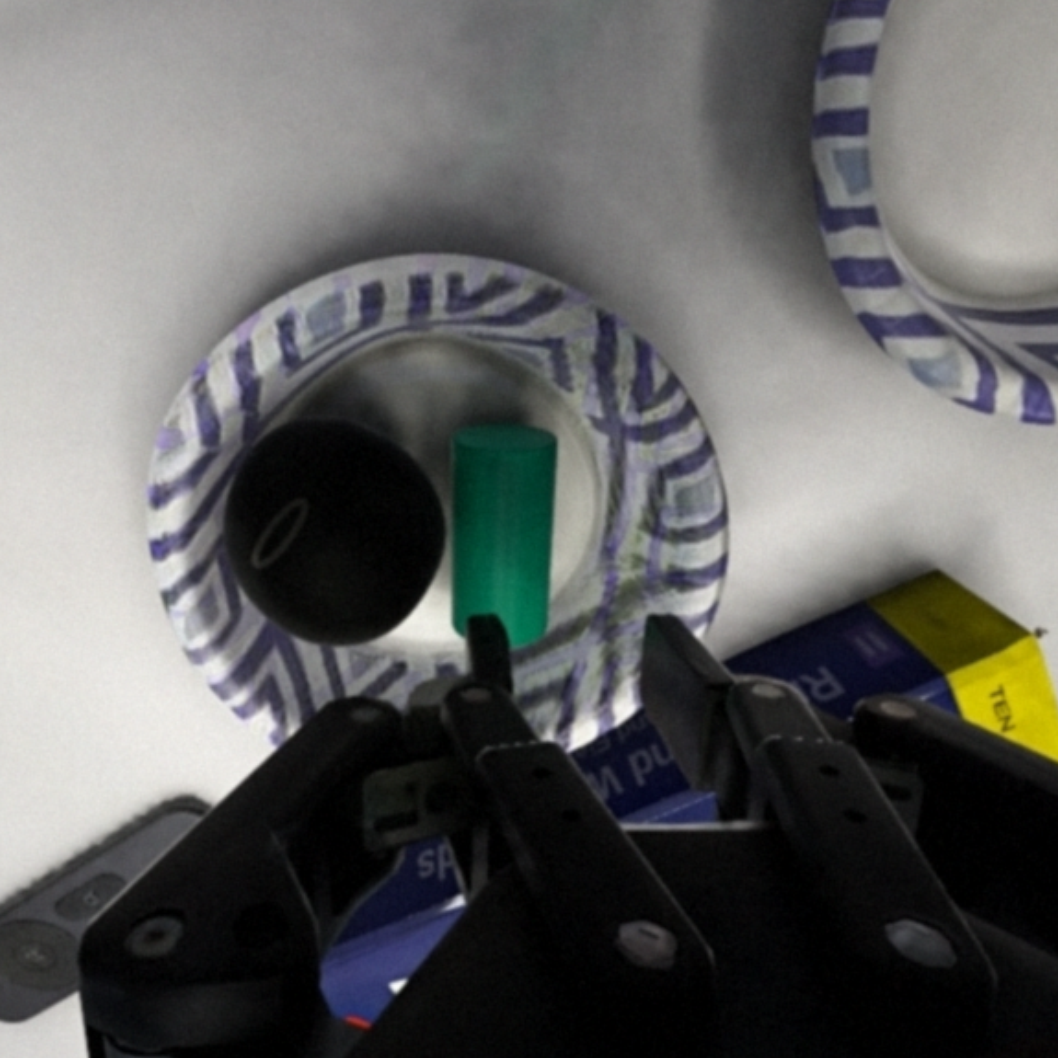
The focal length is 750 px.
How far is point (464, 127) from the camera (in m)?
0.191
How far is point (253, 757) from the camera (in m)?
0.266
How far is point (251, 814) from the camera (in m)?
0.093
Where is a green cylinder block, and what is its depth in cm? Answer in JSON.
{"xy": [492, 470], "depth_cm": 19.3}
